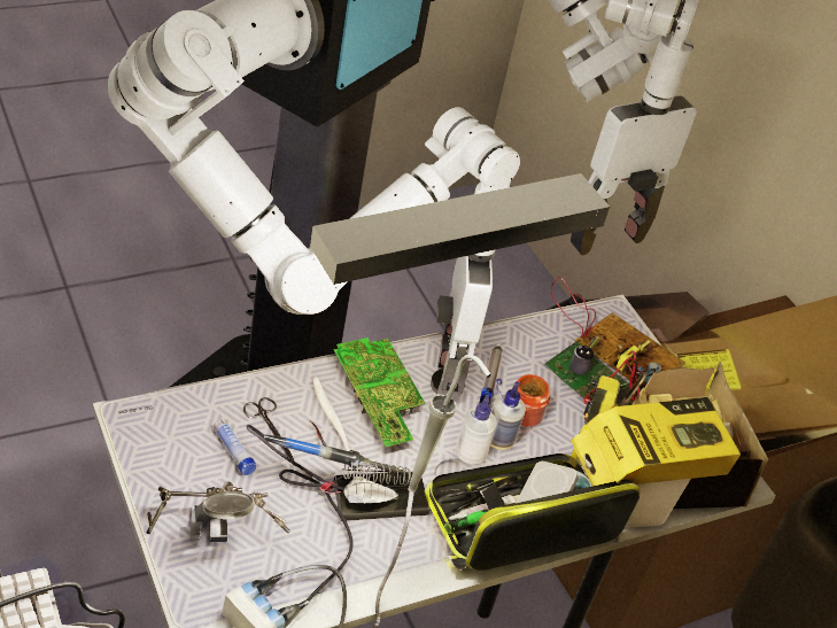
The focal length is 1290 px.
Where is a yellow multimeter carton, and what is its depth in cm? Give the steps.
Pixel: (667, 446)
Edge pixels: (575, 451), (730, 434)
Apparent span = √((730 − 575)² + (451 − 434)²) = 156 px
Actual span ≈ 23.2 cm
Distance from the camera = focal length × actual span / apparent span = 1290 × 23.2 / 156 = 191.8 cm
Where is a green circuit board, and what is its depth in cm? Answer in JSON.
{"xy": [382, 380], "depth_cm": 212.0}
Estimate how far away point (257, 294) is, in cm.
249.4
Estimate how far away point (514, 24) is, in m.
3.563
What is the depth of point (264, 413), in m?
2.085
